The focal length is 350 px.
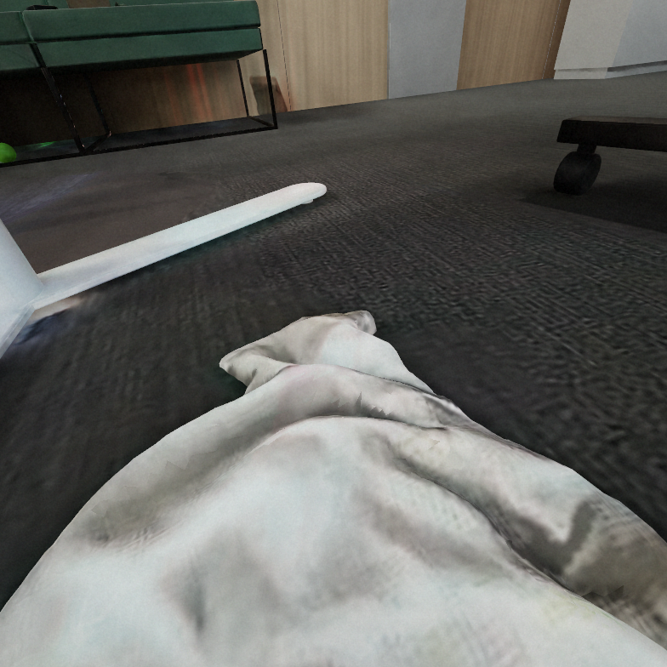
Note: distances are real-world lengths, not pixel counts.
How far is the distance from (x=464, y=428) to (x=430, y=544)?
0.219 feet

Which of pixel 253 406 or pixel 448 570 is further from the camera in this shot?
pixel 253 406

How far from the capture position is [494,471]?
181 millimetres

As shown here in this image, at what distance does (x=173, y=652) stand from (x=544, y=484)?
17.5 centimetres

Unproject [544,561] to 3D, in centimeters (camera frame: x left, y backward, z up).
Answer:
(-9.3, -15.8, -10.1)

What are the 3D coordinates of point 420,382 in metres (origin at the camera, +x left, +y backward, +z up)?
(-0.059, -0.237, -0.033)

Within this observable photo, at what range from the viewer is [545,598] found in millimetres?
128

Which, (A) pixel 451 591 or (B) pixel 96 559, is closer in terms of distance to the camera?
(A) pixel 451 591

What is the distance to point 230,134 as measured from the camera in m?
1.443

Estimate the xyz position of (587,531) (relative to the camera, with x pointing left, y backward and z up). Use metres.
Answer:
(-0.110, -0.155, -0.086)

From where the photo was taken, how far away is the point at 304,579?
0.152m

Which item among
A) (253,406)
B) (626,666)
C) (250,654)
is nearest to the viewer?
(626,666)

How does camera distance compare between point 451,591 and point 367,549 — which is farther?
point 367,549

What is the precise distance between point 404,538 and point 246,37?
1.700 meters

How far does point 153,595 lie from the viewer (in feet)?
0.470

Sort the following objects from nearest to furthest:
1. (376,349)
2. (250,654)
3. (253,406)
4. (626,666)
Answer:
1. (626,666)
2. (250,654)
3. (253,406)
4. (376,349)

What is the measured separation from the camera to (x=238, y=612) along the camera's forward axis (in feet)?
0.468

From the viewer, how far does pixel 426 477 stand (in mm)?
185

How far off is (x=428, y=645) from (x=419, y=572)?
2.4 centimetres

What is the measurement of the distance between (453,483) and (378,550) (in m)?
0.055

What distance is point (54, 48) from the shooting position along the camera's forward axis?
1.128 metres

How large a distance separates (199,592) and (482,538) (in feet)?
0.399

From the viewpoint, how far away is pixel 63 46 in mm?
1132
